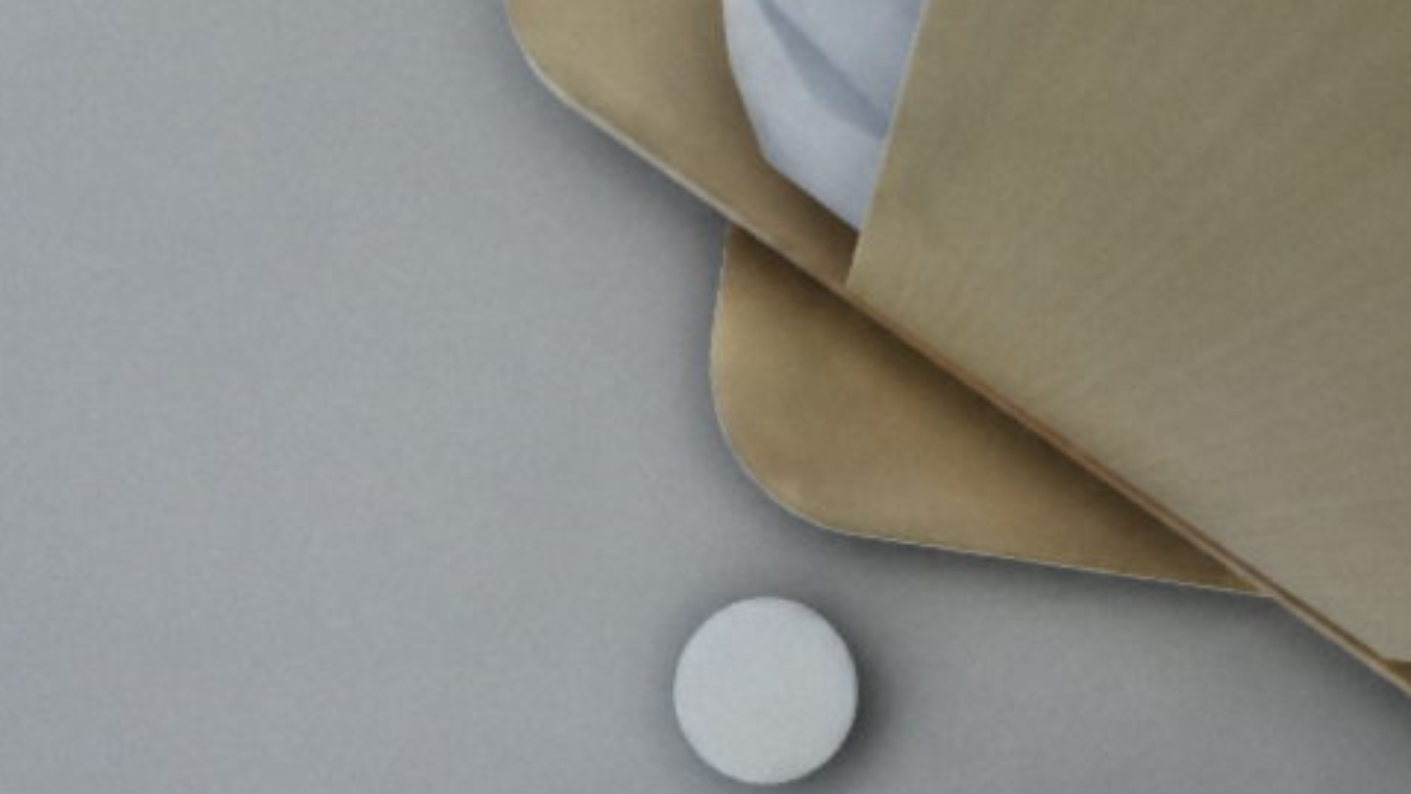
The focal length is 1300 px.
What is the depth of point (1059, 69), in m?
0.094
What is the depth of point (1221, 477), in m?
0.159
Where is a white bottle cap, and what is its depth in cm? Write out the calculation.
Position in the image: (786, 692)
Endpoints: (767, 596), (767, 782)
Span in the image = 782 − 596 = 186 px
Actual span ≈ 2.9 cm
Depth = focal length × actual span ÷ span in the image = 1300 × 2.9 ÷ 186 = 20.3 cm
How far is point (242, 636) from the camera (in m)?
0.212
